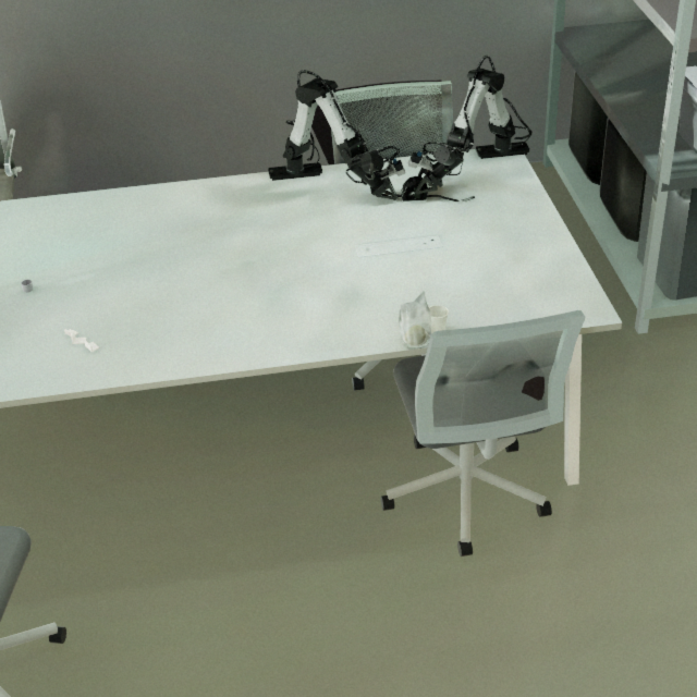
What's the camera depth reading for the clear plastic bag located at (420, 332) (feet)? No need to be exact. Number only. 13
How long would a straight line from the spot at pixel (194, 293) to the black boxy gadget located at (408, 192) be (feet)? No need to be exact. Number only. 3
Compute the depth of the long flat strip located at (402, 244) in camera coordinates. Answer in feet. No need to be exact. Number only. 14
In this photo, does the spot at pixel (194, 293) lie less than 20 feet from the point the shot was taken from? yes
Roughly how far is the long flat strip located at (402, 244) from the clear plastic bag located at (420, 332) in the actual scene (feet)? No need to be exact. Number only. 2
How much distance separates the camera from the black boxy gadget located at (408, 192) (feet)? No need to be exact. Number only. 15
Tell me how far into the scene the spot at pixel (484, 320) sits, measured from the camera. Answer in feet. No need to be exact. Number only. 13
What's the distance from my viewpoint to the spot at pixel (304, 263) (feet)? No need to be exact. Number only. 14
